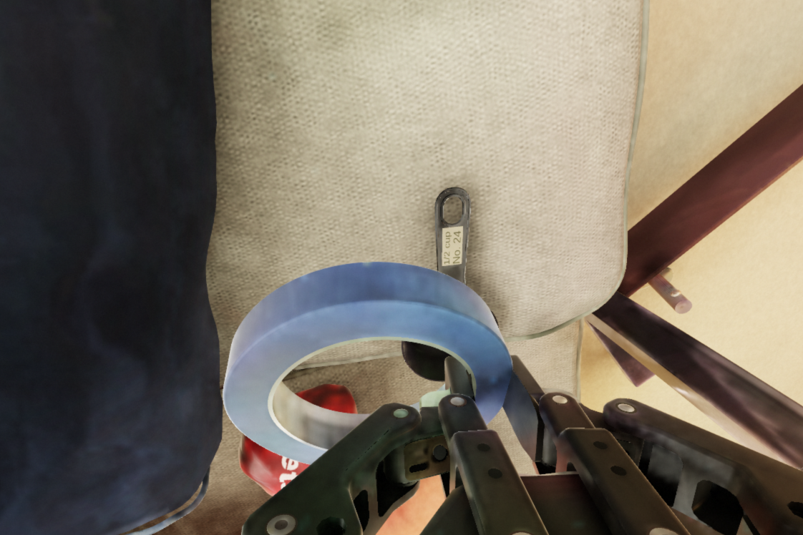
(1) Q: Based on the wrist camera image, which vertical direction must the end effector shift to point directly at the black measuring cup at pixel x=451, y=238? Reply in plain English.
Solution: Camera frame says up.
(2) The black measuring cup at pixel x=451, y=238: still ahead of the fingertips after they advance 0.2 meters in the direction they face? Yes or no?
Solution: No
